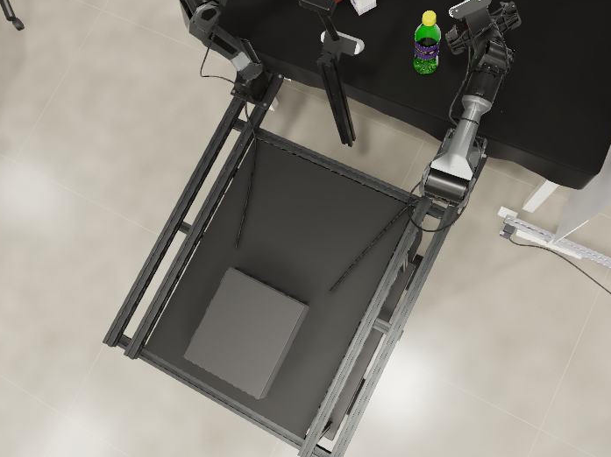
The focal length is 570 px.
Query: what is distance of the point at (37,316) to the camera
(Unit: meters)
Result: 2.39 metres.
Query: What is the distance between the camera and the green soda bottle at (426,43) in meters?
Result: 1.36 metres.
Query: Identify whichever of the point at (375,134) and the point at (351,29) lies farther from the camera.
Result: The point at (375,134).
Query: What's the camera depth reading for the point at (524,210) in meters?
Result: 2.14 metres.
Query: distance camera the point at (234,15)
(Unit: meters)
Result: 1.66 metres.
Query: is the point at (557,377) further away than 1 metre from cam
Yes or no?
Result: Yes.
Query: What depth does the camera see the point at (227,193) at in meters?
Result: 1.63 metres.
